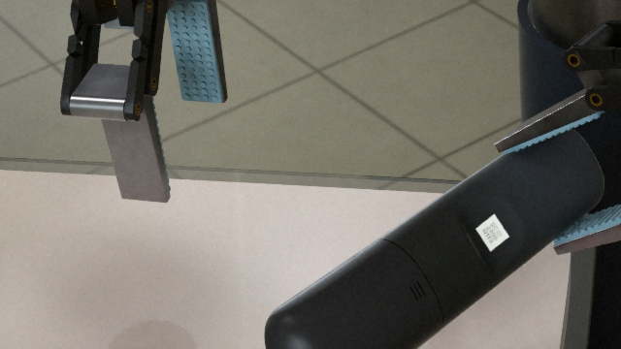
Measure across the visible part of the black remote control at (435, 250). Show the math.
Actual size ~ 4.9 cm
Edges: (411, 215), (472, 304)
Size in the image = sqrt((472 - 411)**2 + (304 - 215)**2) = 108 px
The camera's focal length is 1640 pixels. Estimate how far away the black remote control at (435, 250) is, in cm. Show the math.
Depth = focal length * actual size / size in the image = 1640 * 4.9 / 108 = 74.4 cm
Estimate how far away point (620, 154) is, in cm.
109.3
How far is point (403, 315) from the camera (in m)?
0.718
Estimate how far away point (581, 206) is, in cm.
78.5
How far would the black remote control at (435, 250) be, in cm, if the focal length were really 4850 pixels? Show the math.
Depth = focal length * actual size / size in the image = 4850 * 4.9 / 108 = 220.0 cm
